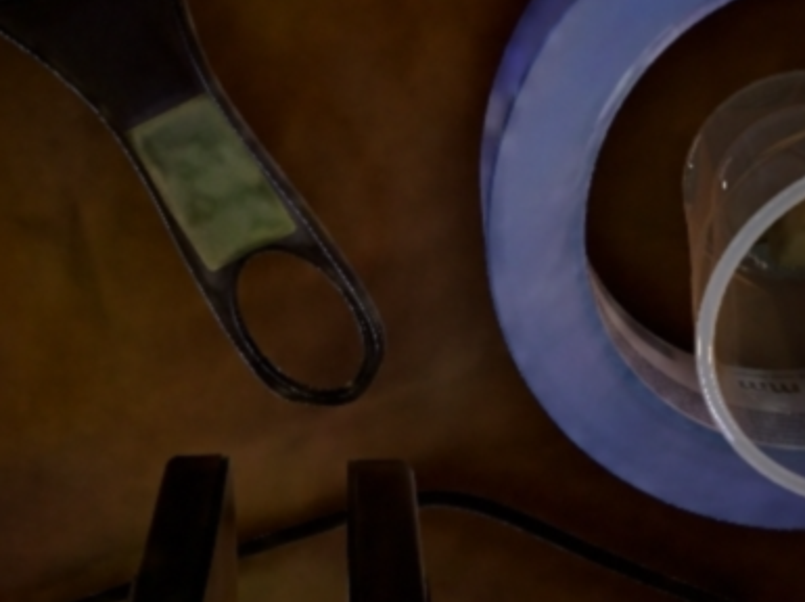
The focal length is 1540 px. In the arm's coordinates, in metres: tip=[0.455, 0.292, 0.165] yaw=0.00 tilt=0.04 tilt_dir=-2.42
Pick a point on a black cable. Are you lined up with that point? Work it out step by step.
Black cable: pixel (592, 550)
Going straight down, the gripper lands at: (325, 276)
Gap right in the image ≈ 0.046 m
Gap up in the image ≈ -0.064 m
Image right, in the arm's axes = (cos(yaw), sin(yaw)) = (cos(0.00), sin(0.00)) = (1.000, 0.000)
Image up, in the arm's axes = (-sin(yaw), cos(yaw)) = (0.000, 1.000)
Move = gap right * image right + gap up * image up = 0.046 * (1.000, 0.000) + (-0.064) * (0.000, 1.000) = (0.046, -0.064) m
Goal = tip + move = (0.455, 0.292) + (0.046, -0.064) = (0.501, 0.228) m
Distance to move = sqrt(0.046^2 + (-0.064)^2) = 0.079 m
Lined up (within 0.02 m)? 0.079 >= 0.02, so no
